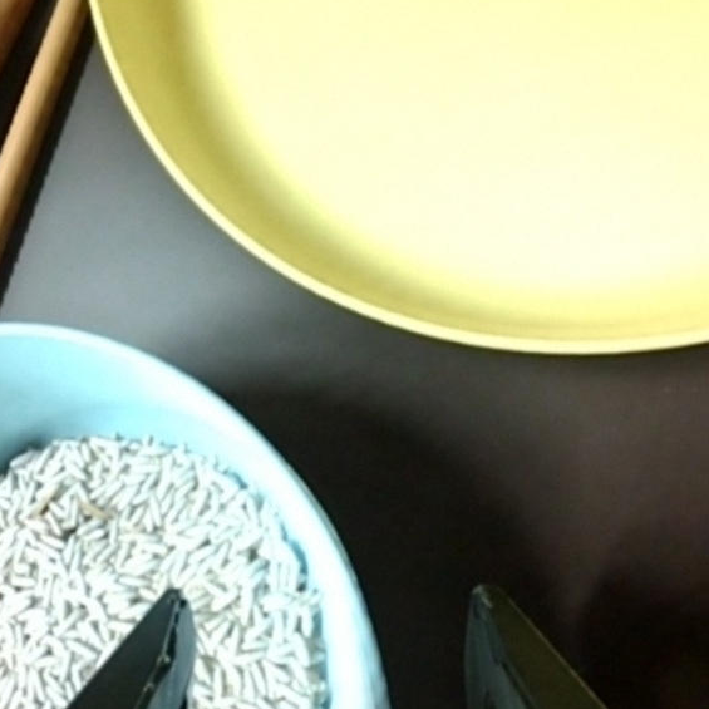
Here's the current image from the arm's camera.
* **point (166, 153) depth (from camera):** 127 millimetres.
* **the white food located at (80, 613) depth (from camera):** 125 millimetres.
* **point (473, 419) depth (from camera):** 137 millimetres.
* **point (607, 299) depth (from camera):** 130 millimetres.
